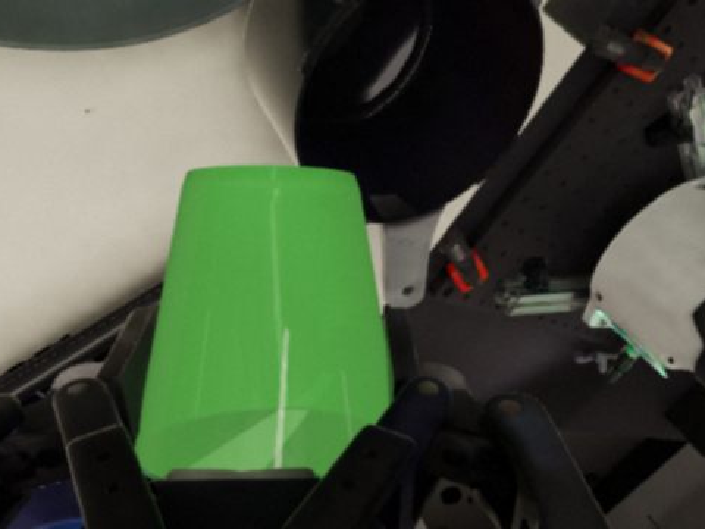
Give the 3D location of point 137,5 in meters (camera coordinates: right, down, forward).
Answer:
(-0.081, -0.097, 0.229)

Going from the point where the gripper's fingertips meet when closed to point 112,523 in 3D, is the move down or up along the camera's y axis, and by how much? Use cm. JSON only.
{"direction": "down", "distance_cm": 2.7}

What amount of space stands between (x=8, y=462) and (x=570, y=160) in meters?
0.453

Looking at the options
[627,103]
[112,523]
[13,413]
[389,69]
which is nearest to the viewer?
[112,523]

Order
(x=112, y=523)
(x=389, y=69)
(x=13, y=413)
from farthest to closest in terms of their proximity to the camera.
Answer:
(x=389, y=69) > (x=13, y=413) > (x=112, y=523)

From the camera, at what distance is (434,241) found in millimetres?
435

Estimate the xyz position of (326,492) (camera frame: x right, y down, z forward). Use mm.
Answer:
(-5, 42, 113)

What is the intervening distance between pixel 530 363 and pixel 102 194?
56.2 centimetres

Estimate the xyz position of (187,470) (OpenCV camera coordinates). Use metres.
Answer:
(-0.034, 0.043, 0.126)

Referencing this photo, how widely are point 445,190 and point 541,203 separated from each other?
9.72 inches

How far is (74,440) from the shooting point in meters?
0.125

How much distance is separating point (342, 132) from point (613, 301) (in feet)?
1.070

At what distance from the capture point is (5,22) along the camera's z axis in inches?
8.16

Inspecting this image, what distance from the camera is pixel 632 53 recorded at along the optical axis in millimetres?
396

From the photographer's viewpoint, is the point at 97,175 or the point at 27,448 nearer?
the point at 27,448

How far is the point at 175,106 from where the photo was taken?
11.25 inches

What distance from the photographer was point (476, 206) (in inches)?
19.66

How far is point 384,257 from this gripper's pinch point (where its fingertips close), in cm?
12.6

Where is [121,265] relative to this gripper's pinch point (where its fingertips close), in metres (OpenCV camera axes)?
(-0.100, -0.018, 0.133)

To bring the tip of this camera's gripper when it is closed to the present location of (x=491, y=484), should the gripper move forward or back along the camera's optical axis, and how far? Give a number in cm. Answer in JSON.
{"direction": "back", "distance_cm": 5.3}

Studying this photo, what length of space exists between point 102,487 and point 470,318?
51.8 cm

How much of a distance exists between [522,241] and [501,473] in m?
0.415

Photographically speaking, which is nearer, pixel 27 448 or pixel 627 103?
pixel 27 448

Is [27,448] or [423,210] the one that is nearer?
[27,448]

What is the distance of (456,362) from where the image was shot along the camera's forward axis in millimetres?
649

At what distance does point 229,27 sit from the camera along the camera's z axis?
273 millimetres

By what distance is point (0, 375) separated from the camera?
34.2cm
